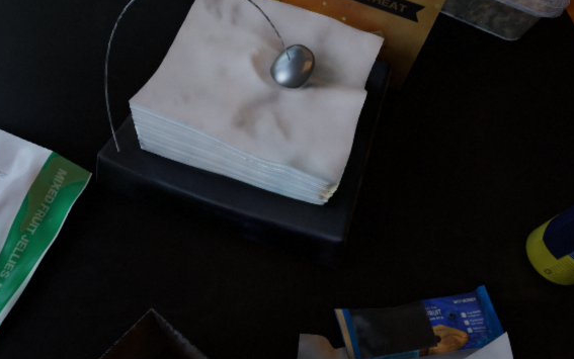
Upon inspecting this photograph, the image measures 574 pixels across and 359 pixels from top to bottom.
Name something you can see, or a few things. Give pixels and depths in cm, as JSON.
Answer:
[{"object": "snack packet", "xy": [466, 312], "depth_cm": 37.6}, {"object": "black tray", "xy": [129, 170], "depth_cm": 36.8}]

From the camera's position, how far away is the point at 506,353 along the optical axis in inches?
12.95

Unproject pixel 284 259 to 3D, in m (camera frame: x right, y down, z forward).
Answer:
(-0.002, 0.070, 0.389)

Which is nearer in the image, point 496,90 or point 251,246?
point 251,246

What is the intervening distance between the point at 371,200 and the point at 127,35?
1.064 ft

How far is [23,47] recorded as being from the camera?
46.7cm

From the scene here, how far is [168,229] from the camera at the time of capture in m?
0.388

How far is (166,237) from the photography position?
0.384m

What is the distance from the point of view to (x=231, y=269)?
14.87 inches

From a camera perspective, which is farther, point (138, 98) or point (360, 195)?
point (360, 195)

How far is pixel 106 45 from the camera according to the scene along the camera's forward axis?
484 millimetres

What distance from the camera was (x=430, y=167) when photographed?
462 millimetres

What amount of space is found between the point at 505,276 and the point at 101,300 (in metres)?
0.354

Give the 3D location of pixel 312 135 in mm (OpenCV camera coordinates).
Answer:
(20, -35, 354)

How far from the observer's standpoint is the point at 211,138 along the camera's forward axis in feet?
1.114

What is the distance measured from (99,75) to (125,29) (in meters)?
0.072

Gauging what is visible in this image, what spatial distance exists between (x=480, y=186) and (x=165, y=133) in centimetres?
31.6

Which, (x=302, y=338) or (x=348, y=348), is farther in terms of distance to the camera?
(x=348, y=348)
